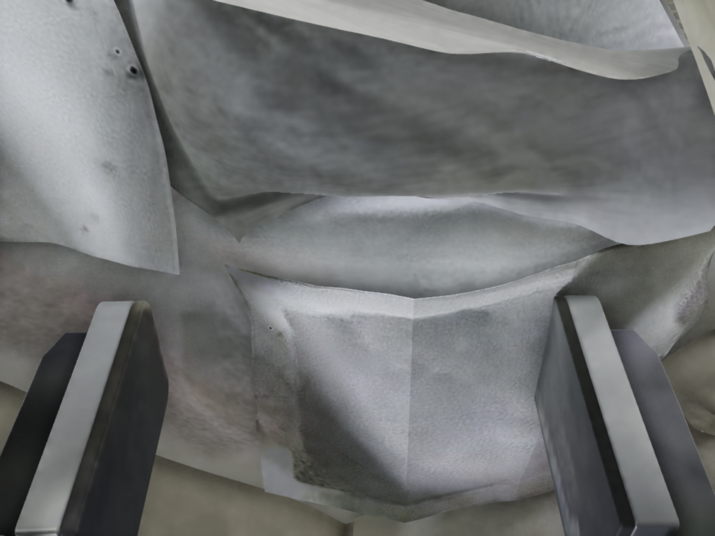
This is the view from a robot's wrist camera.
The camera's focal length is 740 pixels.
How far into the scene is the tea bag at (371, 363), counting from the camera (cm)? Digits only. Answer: 10.8
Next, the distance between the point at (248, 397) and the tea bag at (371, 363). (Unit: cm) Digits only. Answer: 2.9
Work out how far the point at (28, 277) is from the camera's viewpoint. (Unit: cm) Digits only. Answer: 11.1
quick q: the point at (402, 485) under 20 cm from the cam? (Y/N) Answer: Y.
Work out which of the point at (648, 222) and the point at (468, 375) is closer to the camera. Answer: point at (648, 222)
